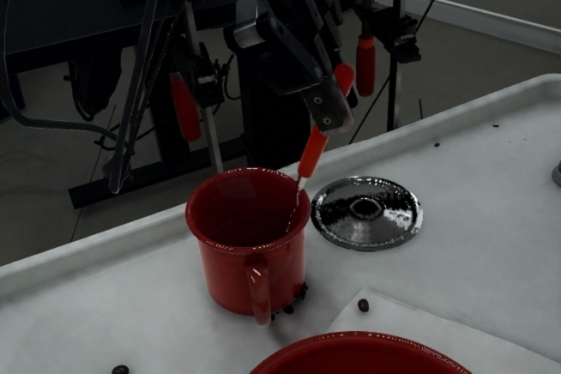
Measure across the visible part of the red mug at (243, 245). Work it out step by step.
Real size ≈ 11.4 cm
Edge pixels: (237, 314), (252, 167)
Size in pixels = sqrt((252 - 237)^2 + (314 - 167)^2) = 148 px
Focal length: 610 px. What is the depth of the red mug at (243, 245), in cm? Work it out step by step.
Depth = focal length * real size / size in pixels = 610 * 11.4 / 148 = 47.0 cm
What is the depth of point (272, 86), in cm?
32.1
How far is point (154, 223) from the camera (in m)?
0.528
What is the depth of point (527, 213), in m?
0.525
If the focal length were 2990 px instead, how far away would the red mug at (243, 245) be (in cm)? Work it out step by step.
Depth = focal length * real size / size in pixels = 2990 * 11.4 / 148 = 230.3 cm
